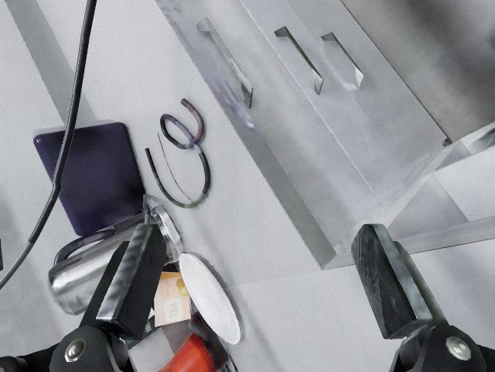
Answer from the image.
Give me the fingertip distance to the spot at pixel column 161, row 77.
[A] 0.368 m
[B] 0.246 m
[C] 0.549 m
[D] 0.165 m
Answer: [A]
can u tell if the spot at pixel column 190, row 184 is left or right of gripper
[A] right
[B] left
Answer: [B]
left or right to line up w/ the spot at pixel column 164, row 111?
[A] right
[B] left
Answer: [B]
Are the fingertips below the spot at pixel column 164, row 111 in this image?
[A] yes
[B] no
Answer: [A]
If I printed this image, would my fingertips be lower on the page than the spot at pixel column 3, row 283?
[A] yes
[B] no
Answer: [B]
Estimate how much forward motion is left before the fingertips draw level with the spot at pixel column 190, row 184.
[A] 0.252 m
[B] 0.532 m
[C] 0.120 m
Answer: [A]
